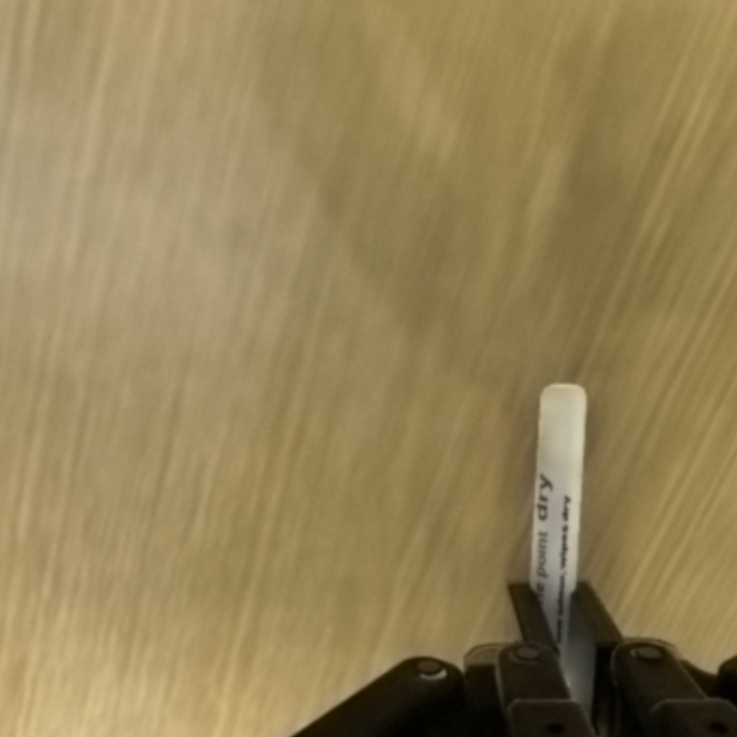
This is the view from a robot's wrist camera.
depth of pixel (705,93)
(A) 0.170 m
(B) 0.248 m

A

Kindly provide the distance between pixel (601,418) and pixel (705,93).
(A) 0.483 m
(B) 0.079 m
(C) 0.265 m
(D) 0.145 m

B

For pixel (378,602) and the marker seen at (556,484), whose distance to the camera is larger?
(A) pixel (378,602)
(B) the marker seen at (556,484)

A

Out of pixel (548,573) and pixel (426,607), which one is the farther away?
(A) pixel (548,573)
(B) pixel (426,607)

B

